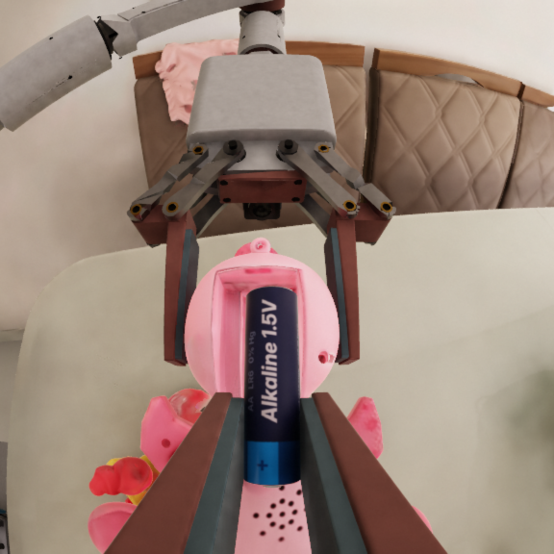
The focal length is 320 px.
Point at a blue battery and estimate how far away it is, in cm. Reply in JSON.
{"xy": [274, 423], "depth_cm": 6.7}
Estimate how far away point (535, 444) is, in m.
0.232
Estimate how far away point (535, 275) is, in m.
0.379
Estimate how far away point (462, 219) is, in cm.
44.9
